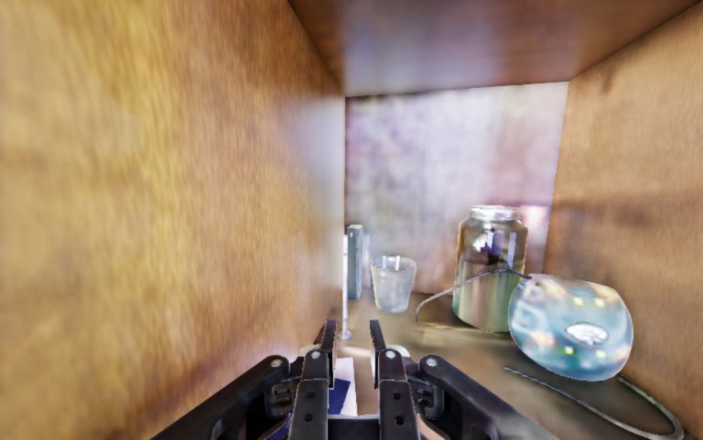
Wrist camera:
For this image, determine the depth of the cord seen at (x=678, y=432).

7.0in

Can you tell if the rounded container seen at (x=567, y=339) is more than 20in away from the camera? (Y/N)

N

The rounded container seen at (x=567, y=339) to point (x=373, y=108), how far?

15.3in

